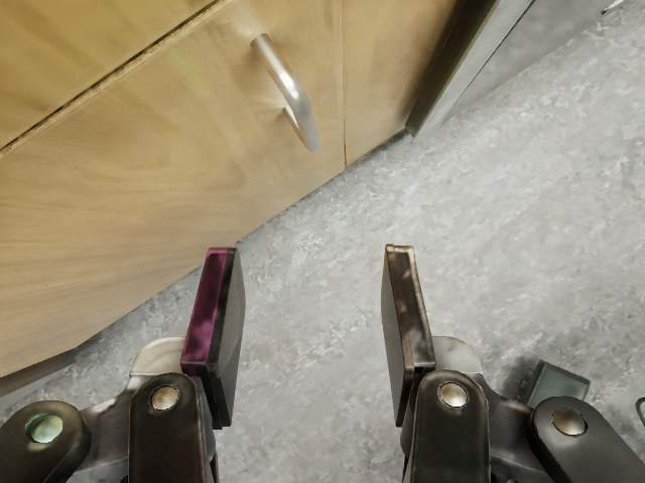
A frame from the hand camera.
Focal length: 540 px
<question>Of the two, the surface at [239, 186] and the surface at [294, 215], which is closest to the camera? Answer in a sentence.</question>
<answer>Measured from the camera, the closer of the surface at [239, 186] and the surface at [294, 215] is the surface at [239, 186].</answer>
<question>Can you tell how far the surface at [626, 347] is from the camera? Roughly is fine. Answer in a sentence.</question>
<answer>The camera sees the surface at [626, 347] at a depth of 82 cm.</answer>
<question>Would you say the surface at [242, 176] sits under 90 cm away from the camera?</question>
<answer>yes</answer>
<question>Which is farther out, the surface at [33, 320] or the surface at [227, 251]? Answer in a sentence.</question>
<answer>Between the surface at [33, 320] and the surface at [227, 251], the object deeper in the scene is the surface at [33, 320].</answer>
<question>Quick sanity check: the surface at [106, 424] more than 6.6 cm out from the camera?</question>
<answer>yes</answer>
